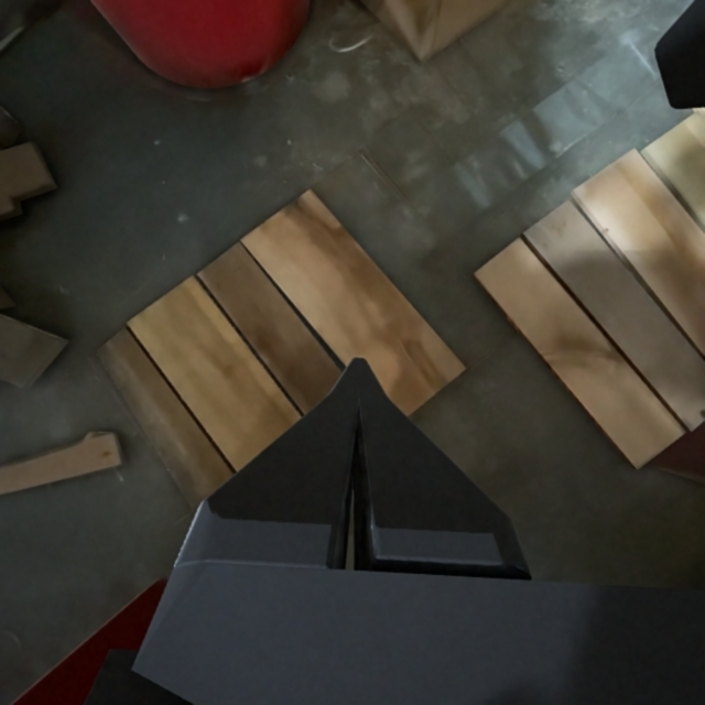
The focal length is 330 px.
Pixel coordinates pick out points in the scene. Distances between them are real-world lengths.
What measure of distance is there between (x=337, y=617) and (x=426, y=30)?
40.7cm

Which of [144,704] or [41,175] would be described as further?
[41,175]

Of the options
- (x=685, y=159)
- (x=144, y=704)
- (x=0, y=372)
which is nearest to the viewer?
(x=144, y=704)

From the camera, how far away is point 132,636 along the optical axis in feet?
0.774

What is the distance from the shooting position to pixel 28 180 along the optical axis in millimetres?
302

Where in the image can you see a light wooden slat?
(552, 305)

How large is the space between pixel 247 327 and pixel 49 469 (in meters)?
0.214

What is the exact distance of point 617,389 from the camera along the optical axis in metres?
0.284

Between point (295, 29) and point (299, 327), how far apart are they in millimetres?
283

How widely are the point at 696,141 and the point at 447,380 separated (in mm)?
316

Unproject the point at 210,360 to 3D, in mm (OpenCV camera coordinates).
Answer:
(-127, 7, 294)

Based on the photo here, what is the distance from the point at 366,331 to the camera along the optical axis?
293 mm

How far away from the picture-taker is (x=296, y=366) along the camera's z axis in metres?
0.292

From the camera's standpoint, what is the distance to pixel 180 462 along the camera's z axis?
0.947ft

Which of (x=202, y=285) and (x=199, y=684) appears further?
(x=202, y=285)

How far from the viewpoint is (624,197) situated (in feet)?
0.974

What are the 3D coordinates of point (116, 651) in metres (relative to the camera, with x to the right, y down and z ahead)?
(-0.048, 0.061, 0.067)

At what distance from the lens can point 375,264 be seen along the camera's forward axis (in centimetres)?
29.7
